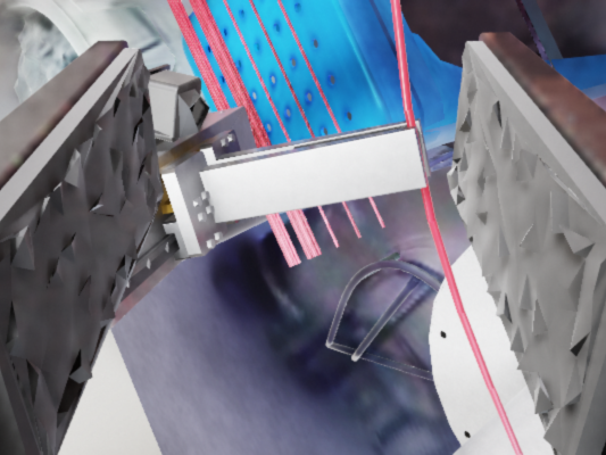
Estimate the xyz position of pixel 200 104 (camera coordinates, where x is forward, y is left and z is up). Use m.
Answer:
(0.278, 0.043, 0.052)

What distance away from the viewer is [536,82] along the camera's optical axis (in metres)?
0.069

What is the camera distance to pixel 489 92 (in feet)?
0.242

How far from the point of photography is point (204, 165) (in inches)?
10.94

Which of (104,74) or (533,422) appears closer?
(104,74)

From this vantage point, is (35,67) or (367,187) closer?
(367,187)

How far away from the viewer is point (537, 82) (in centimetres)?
6.9

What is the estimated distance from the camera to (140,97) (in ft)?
0.283

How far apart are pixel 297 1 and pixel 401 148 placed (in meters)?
0.492

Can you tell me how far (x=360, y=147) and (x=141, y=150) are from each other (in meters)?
0.174

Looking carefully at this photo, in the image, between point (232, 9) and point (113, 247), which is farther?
point (232, 9)

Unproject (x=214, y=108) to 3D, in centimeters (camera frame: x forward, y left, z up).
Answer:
(85.7, 11.4, 15.3)

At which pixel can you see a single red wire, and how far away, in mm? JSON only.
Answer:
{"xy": [447, 265], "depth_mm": 273}

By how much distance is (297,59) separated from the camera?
2.367 ft

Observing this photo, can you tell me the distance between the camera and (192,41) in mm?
835

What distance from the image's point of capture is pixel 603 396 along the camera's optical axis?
0.157 feet

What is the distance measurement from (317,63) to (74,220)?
0.664m

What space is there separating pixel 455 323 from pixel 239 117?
26.02 inches
